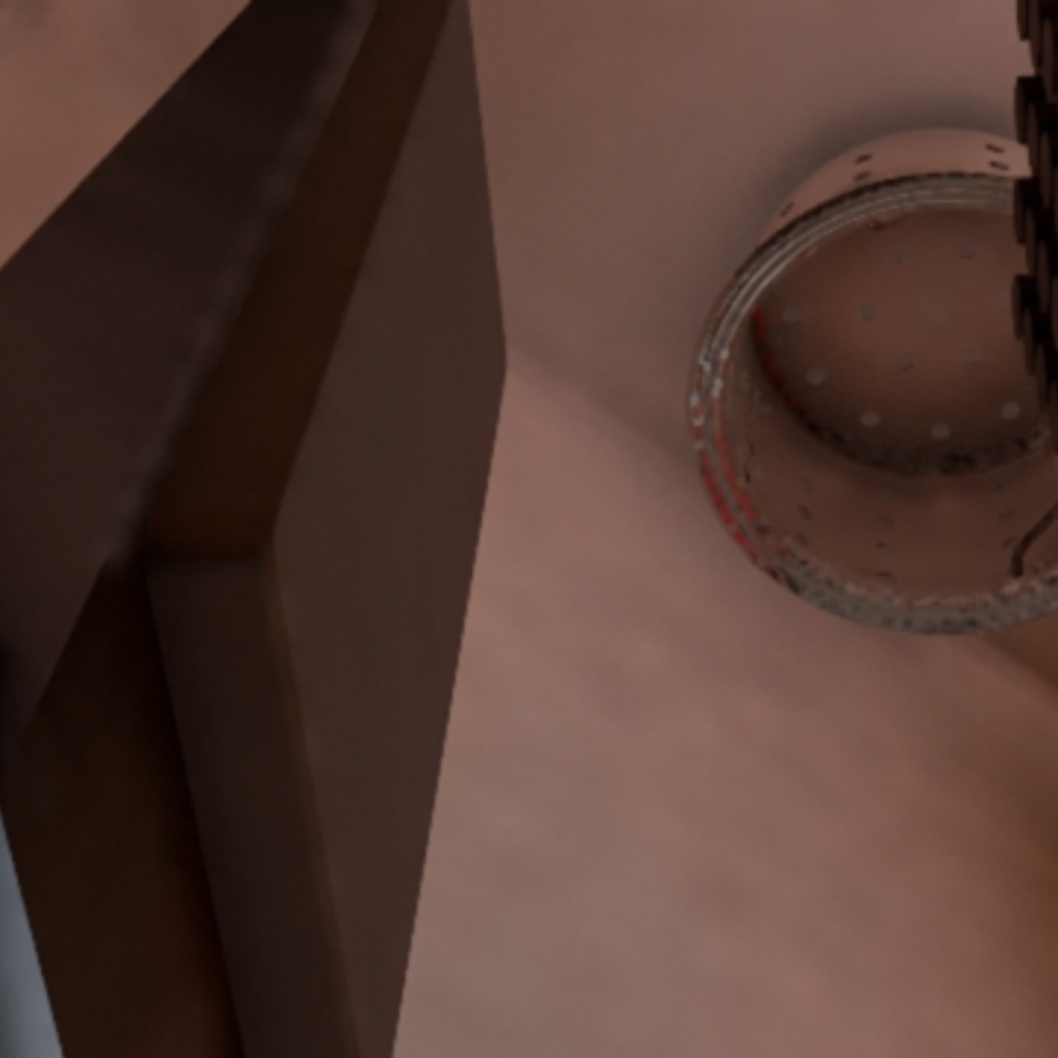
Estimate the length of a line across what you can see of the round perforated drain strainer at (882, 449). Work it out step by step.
Physical span ≈ 7.7 cm
Edges: (834, 158), (914, 634)
Span in pixels = √((914 - 834)² + (634 - 158)²) = 483 px
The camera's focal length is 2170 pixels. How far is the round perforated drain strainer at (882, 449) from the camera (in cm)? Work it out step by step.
Distance = focal length · physical span / span in pixels = 2170 · 7.7 / 483 = 34.6 cm
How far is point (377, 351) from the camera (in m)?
0.067
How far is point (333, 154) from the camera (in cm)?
7.4
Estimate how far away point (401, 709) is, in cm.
6.8
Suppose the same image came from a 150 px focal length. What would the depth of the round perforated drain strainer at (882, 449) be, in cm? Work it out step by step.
Distance = focal length · physical span / span in pixels = 150 · 7.7 / 483 = 2.4 cm
